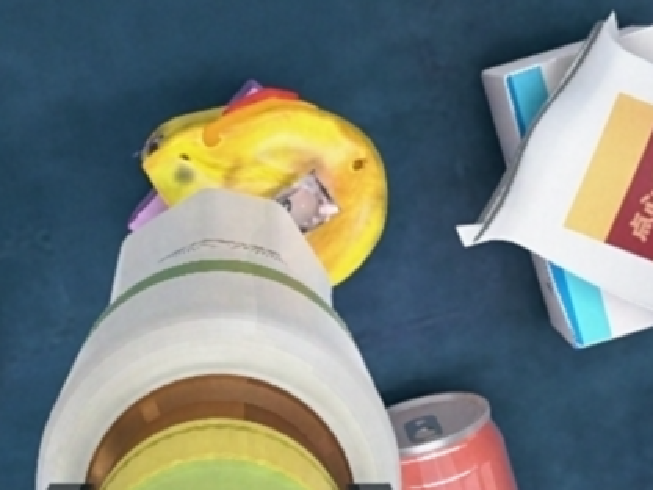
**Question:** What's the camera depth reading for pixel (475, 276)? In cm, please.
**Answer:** Approx. 52.9 cm.

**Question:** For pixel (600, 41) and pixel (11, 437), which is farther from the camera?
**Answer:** Pixel (11, 437).

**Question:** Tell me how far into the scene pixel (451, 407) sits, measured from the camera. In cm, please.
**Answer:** Approx. 51.7 cm.

